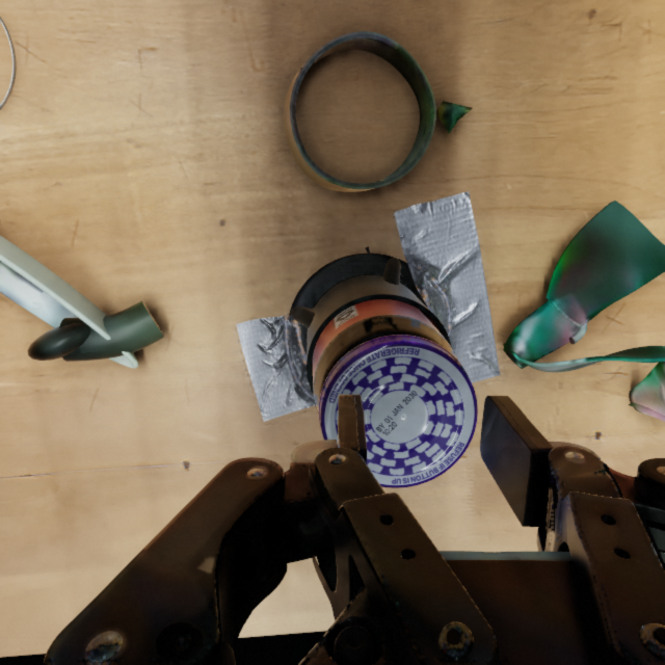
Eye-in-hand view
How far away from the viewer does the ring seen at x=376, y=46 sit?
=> 29.2 cm
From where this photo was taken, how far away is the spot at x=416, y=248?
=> 33.5 cm
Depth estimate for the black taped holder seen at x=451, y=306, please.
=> 34.4 cm
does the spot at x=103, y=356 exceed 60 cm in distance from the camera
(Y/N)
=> N
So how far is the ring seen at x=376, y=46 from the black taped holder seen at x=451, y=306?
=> 16.1 cm
